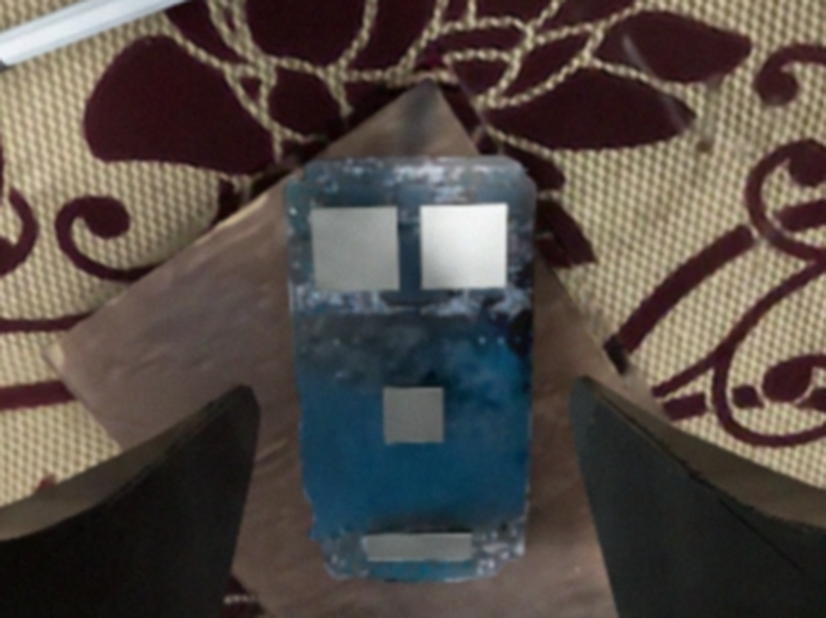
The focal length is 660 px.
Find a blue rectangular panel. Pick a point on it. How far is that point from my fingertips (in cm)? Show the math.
Where the fingertips would meet: pixel (410, 374), depth: about 14.6 cm
Blue rectangular panel: pixel (398, 391), depth: about 16.3 cm
Forward = object depth - fingertip depth = 16.3 - 14.6 = 1.7 cm
Right of the fingertips: about -0.3 cm
Down from the fingertips: about 0.6 cm
Straight-line distance = sqrt(forward^2 + right^2 + down^2) = sqrt(1.7^2 + (-0.3)^2 + 0.6^2) = 1.8 cm
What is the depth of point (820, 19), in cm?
16.0
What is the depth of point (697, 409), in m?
0.19
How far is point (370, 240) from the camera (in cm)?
15.2
